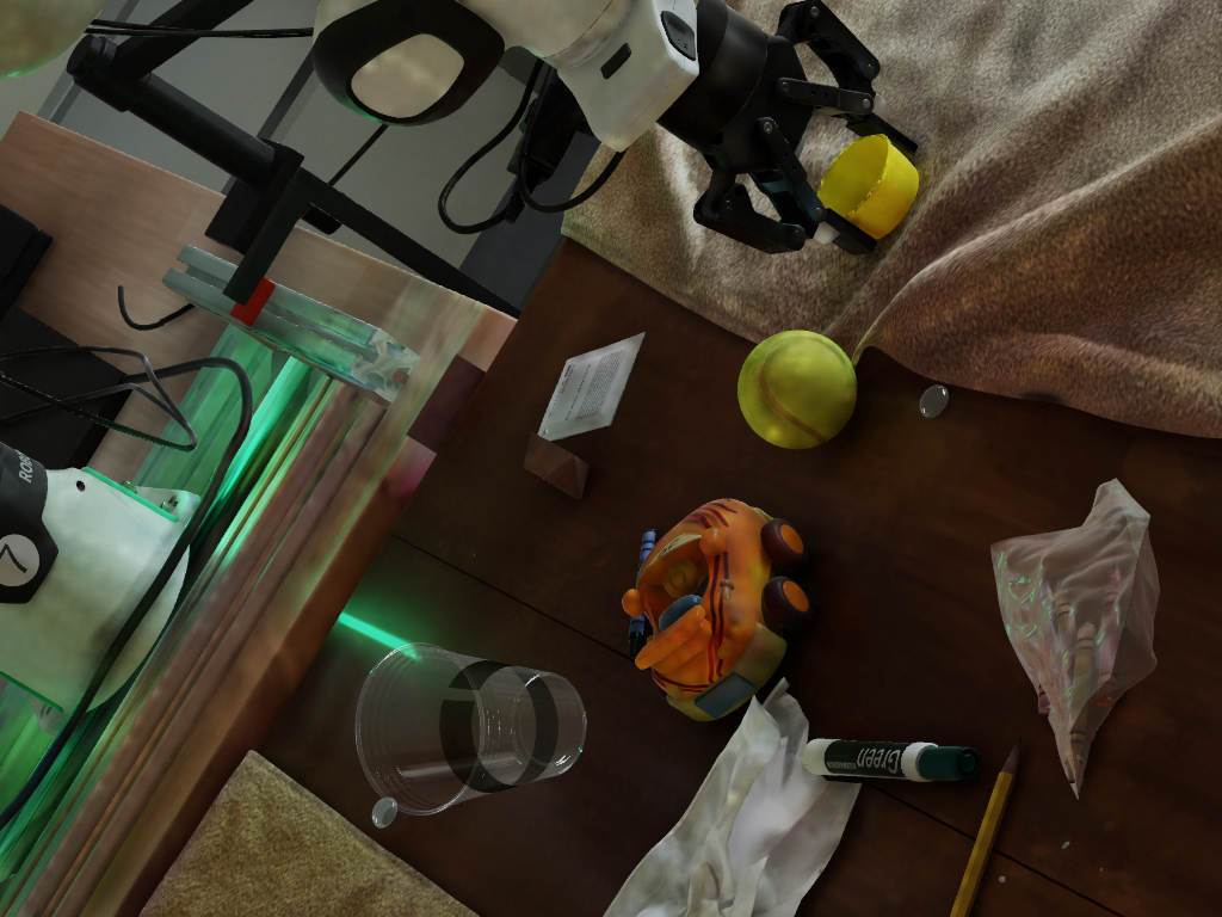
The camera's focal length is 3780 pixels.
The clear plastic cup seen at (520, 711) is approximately 9 cm in width.
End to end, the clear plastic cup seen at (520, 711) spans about 13 cm.
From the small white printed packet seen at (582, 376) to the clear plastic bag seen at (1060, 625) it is 64 cm.
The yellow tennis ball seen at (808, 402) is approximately 6 cm in width.
